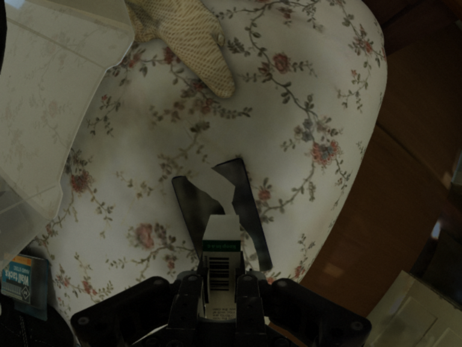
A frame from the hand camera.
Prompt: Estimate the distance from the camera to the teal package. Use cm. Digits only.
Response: 23.4

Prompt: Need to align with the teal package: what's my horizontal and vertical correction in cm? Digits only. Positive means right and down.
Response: (-33.4, 11.9)

